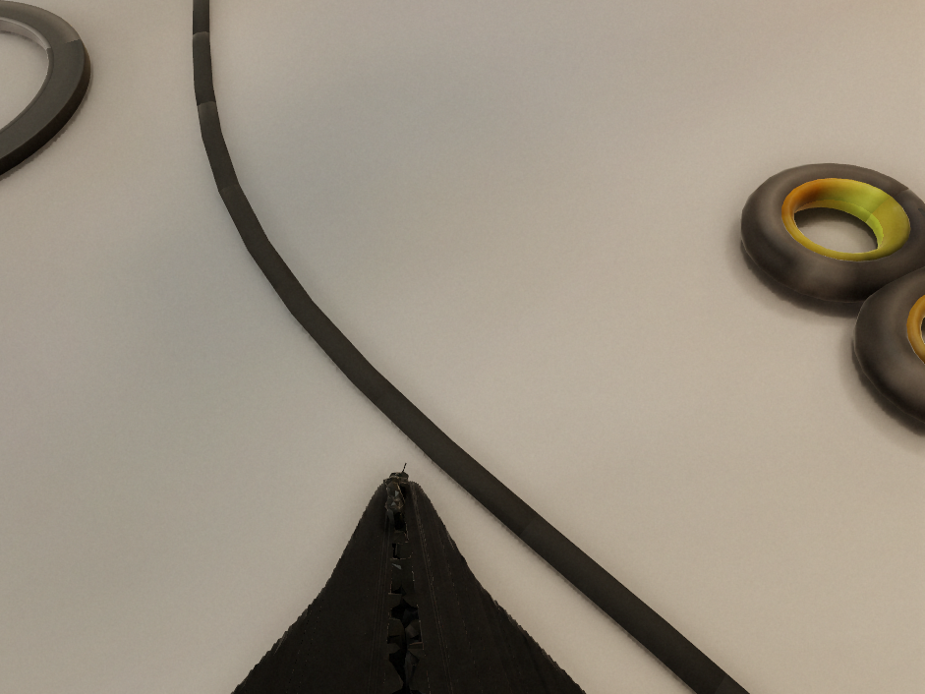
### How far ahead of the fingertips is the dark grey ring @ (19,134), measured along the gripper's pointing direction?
Approximately 0.097 meters.

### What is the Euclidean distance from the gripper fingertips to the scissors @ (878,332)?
It's 0.097 meters.

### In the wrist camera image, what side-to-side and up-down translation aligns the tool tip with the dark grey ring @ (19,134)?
Translate 0.100 meters to the left and 0.045 meters up.

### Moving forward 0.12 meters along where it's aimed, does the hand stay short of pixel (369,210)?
No.

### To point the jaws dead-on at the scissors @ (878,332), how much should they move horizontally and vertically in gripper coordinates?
To center the scissors @ (878,332) on the tool axis, the gripper moves 0.093 meters to the right and 0.020 meters up.

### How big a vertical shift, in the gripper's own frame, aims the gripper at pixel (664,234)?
Looks like 0.028 meters up.

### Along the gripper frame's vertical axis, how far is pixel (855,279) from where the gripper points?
In the tool frame, the vertical correction needed to align with pixel (855,279) is 0.026 meters up.

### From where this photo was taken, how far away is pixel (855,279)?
About 0.121 meters.

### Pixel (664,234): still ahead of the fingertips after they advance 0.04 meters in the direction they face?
Yes.

